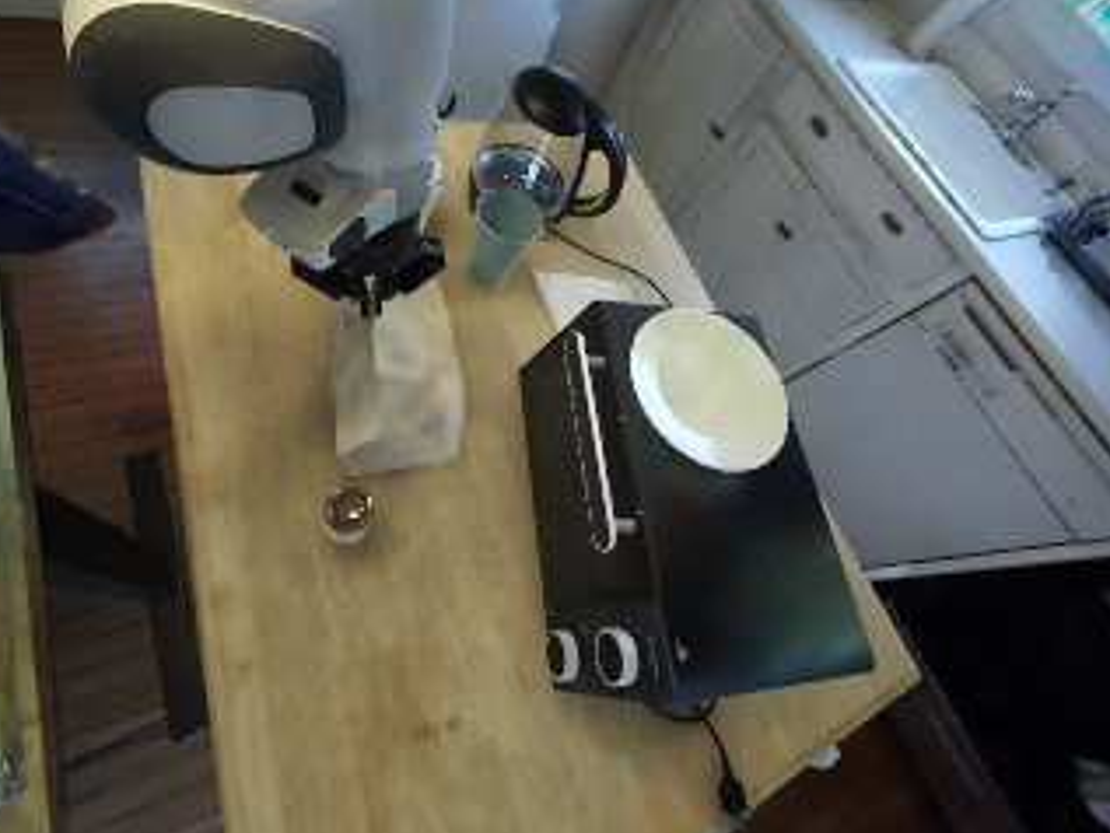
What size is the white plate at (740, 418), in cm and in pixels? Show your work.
Physical span ≈ 17.1 cm
Opposite edges: (644, 325), (773, 454)
Span in the image = √((773 - 644)² + (454 - 325)²) = 182 px
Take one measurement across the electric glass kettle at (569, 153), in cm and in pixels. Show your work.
Physical span ≈ 19.7 cm
Opposite edges: (483, 132), (626, 167)
Span in the image = √((626 - 483)² + (167 - 132)²) = 147 px
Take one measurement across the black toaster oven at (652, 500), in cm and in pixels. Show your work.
Physical span ≈ 28.3 cm
Opposite edges: (536, 520), (812, 474)
Span in the image = √((812 - 536)² + (520 - 474)²) = 280 px
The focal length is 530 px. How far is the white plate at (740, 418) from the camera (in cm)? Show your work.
Depth = focal length × physical span / span in the image = 530 × 17.1 / 182 = 49.8 cm
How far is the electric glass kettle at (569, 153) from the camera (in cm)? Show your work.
Depth = focal length × physical span / span in the image = 530 × 19.7 / 147 = 71.0 cm
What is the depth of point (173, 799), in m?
1.071
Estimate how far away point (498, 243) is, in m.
0.653
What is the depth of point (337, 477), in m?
0.587
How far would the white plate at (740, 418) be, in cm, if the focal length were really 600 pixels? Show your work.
Depth = focal length × physical span / span in the image = 600 × 17.1 / 182 = 56.4 cm
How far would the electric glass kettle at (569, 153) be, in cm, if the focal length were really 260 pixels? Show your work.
Depth = focal length × physical span / span in the image = 260 × 19.7 / 147 = 34.8 cm
